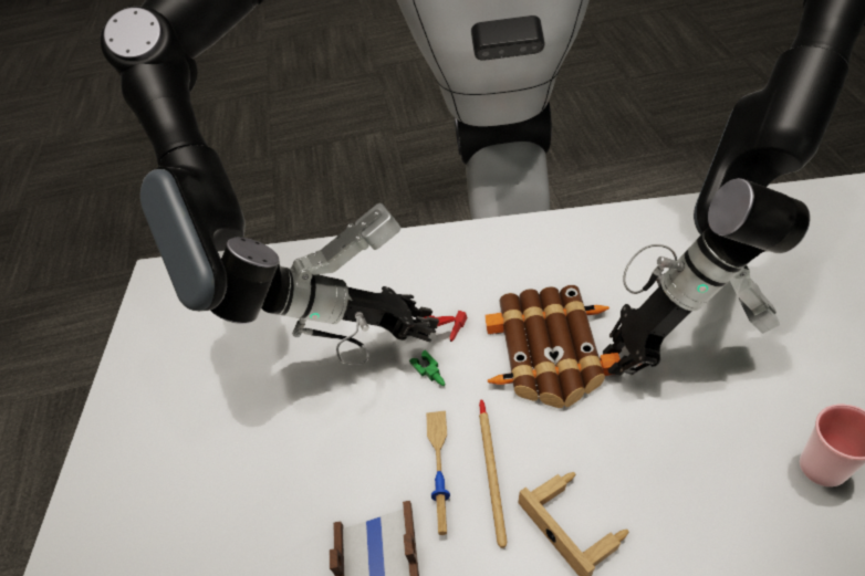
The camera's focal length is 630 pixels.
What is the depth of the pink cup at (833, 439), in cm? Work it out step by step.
Real size ≈ 6.7 cm
Endpoints: (815, 421), (861, 467)
Size in pixels = √((861 − 815)² + (467 − 421)²) = 65 px
Distance = focal length × real size / size in pixels = 630 × 6.7 / 65 = 64.9 cm
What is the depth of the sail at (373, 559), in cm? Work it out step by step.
Real size ≈ 9.6 cm
Endpoints: (329, 564), (416, 555)
Size in pixels = √((416 − 329)² + (564 − 555)²) = 87 px
Distance = focal length × real size / size in pixels = 630 × 9.6 / 87 = 69.5 cm
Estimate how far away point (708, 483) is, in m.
0.744
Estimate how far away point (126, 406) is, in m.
0.894
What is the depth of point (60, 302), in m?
2.136
